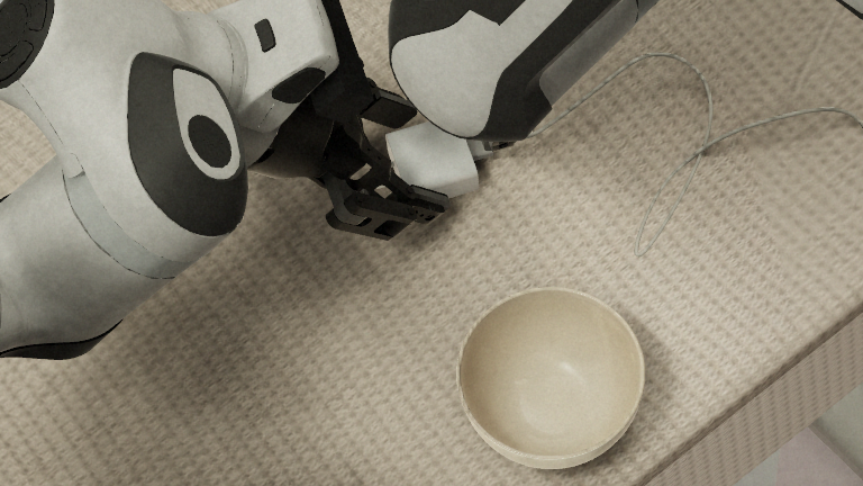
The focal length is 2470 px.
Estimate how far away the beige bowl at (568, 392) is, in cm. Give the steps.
Real span ≈ 11.8 cm
Edge pixels: (485, 311), (616, 442)
Span in pixels = sqrt((616 - 485)^2 + (442 - 311)^2) = 185 px
Distance from the camera = focal length * real span / span in pixels = 2470 * 11.8 / 185 = 157.5 cm
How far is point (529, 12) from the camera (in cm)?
118.3
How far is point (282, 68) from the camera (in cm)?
142.8
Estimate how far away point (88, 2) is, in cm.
136.2
